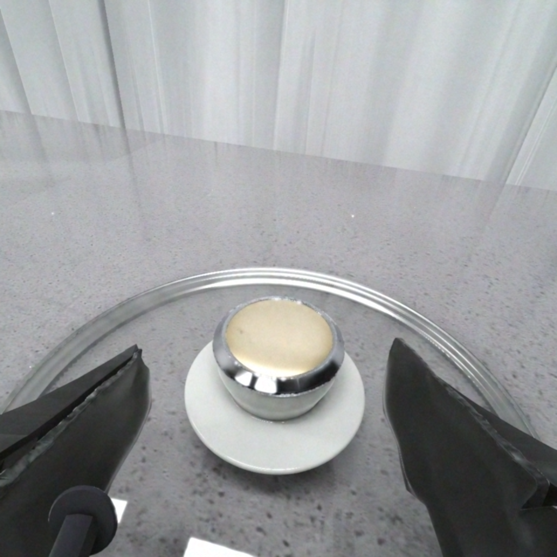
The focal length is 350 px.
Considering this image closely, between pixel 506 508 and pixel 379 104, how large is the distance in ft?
1.606

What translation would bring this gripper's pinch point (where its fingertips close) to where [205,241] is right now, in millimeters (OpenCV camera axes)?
(-58, -62, 180)

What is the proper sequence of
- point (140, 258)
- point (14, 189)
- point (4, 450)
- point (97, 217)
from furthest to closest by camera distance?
point (14, 189), point (97, 217), point (140, 258), point (4, 450)

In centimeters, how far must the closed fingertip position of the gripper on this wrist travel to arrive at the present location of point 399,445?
4.2

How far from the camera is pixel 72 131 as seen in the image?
52.9 centimetres

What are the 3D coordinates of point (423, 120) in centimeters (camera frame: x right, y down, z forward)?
(18.3, -20.0, 44.7)

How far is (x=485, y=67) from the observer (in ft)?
1.316

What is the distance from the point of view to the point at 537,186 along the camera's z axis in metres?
0.452

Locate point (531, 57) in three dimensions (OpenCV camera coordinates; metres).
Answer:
(0.280, -0.245, 0.392)

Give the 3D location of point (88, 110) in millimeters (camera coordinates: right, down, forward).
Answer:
(-307, -271, 571)

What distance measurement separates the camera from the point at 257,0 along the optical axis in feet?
1.419

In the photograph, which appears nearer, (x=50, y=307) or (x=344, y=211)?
(x=50, y=307)

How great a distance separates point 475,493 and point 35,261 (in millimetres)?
290

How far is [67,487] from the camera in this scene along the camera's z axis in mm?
69

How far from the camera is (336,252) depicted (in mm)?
292

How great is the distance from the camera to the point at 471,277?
0.896 feet

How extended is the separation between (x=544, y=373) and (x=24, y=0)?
29.69 inches

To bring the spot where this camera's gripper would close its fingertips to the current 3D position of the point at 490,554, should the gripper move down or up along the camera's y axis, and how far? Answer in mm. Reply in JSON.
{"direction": "down", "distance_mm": 19}

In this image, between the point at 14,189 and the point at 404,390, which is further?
the point at 14,189

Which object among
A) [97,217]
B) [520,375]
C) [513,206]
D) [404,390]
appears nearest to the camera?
[404,390]

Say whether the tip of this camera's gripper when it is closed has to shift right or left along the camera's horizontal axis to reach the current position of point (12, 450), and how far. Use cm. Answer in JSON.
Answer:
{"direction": "left", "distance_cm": 4.0}

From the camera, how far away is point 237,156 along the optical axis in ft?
1.576

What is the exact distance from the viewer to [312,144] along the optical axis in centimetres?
50.6

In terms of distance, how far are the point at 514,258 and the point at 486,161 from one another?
8.71 inches

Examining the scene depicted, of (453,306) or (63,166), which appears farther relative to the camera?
(63,166)

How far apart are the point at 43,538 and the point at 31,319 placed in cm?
18.2

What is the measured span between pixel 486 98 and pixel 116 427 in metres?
0.504
